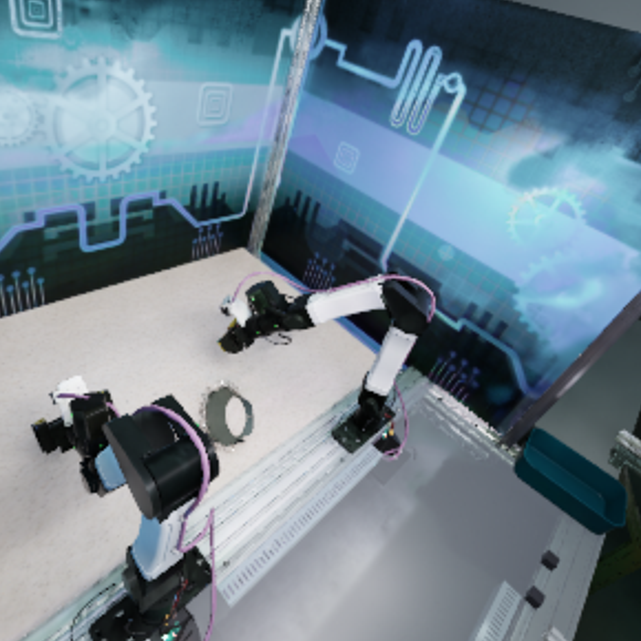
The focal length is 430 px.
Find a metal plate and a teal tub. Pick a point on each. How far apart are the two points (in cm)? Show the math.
Metal plate: at (219, 432), depth ~ 99.4 cm
Teal tub: at (602, 511), depth ~ 106.8 cm
Offset across the image ~ 96.7 cm
Depth offset = 106.8 - 99.4 = 7.4 cm
Straight-line distance = sqrt(offset across the image**2 + depth offset**2) = sqrt(96.7**2 + 7.4**2) = 97.0 cm
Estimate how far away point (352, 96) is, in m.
1.230
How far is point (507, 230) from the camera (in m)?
1.040
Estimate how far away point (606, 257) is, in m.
0.915
